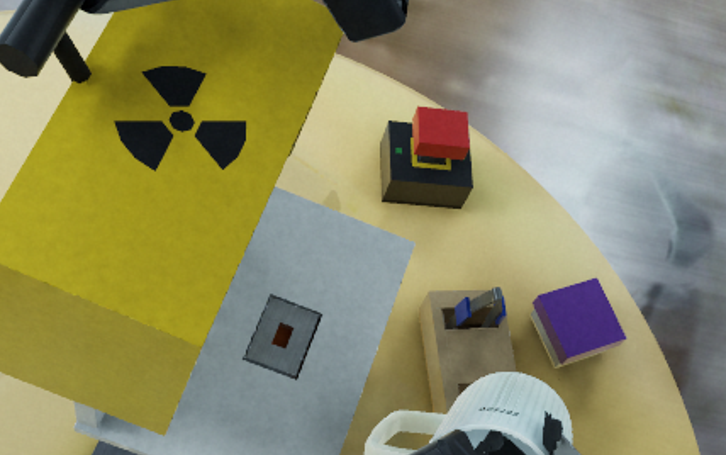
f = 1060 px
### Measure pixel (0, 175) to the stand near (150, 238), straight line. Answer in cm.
51.1 cm.

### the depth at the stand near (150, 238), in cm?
51.1 cm.

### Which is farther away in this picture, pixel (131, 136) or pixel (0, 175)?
Pixel (0, 175).

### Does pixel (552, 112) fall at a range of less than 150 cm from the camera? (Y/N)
N.

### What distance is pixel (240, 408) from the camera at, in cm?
68.6 cm.

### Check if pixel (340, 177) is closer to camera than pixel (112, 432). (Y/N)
N.

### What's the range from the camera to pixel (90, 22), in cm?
106.7 cm.

